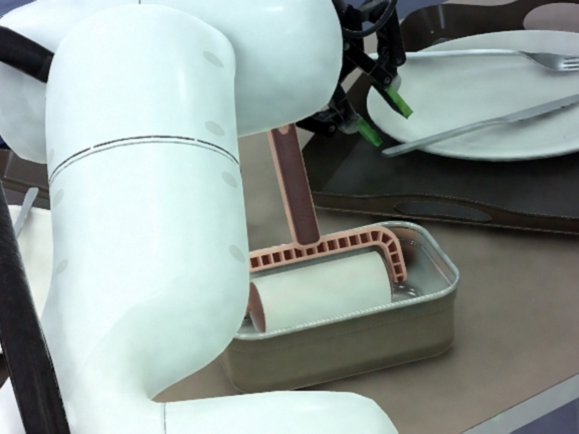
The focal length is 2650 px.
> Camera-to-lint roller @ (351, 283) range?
About 1.99 meters.
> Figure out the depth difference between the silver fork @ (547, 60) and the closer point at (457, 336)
About 0.38 meters.
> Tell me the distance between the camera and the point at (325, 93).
About 1.61 meters.
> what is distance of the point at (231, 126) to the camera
About 1.51 meters.
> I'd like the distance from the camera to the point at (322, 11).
About 1.60 meters.
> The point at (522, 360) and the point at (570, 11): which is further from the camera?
The point at (570, 11).
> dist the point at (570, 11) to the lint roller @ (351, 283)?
About 0.61 meters.
